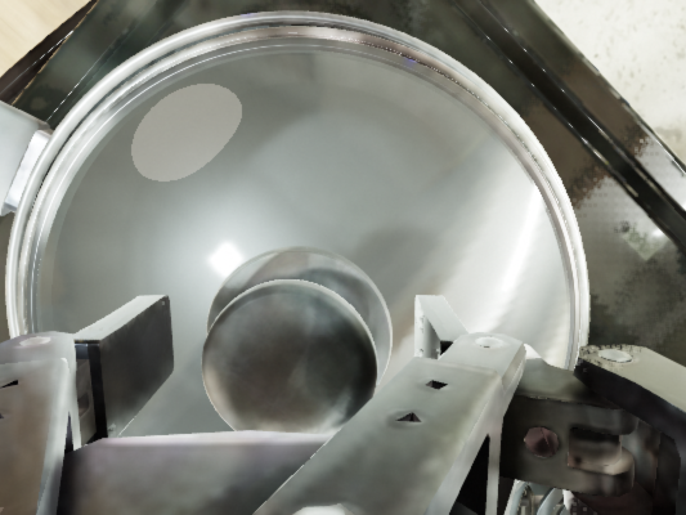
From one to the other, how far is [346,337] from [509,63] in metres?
0.192

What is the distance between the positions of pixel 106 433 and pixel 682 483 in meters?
0.094

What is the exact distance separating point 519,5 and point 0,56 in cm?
127.6

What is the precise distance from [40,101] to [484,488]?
0.266 meters

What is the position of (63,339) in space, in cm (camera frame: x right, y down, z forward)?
(-4.8, 1.4, 8.7)

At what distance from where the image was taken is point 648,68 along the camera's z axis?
0.980 feet

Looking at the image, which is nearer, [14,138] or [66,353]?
[66,353]

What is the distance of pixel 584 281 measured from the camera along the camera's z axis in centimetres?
16.3

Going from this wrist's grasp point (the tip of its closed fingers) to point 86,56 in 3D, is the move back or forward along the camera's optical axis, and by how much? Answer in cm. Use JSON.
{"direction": "forward", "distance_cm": 10.2}

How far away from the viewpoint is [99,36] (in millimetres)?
238

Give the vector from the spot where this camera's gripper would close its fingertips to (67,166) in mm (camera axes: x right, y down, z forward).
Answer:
(-74, -48, 22)

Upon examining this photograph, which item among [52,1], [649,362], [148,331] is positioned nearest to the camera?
[649,362]

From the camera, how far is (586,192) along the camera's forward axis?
26.0 cm

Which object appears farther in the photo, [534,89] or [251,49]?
[534,89]

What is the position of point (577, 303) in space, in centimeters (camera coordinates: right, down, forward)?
(7.7, 1.5, 16.3)

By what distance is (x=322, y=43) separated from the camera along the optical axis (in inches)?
6.00

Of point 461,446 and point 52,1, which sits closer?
point 461,446

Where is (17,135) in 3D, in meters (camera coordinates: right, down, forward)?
(-0.105, -0.039, 0.162)

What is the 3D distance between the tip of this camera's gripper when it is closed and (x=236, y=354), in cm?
2.0

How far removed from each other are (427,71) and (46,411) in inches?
5.40

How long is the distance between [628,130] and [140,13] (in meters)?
0.242

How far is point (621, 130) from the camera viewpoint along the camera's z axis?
0.244 m

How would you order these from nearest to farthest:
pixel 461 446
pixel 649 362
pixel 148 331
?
pixel 461 446, pixel 649 362, pixel 148 331

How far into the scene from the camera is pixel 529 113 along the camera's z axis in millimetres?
254

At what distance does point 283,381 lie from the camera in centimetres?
12.2

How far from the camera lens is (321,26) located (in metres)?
0.157

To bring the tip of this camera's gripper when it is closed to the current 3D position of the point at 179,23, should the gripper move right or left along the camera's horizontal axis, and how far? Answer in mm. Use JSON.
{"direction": "left", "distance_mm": 68}
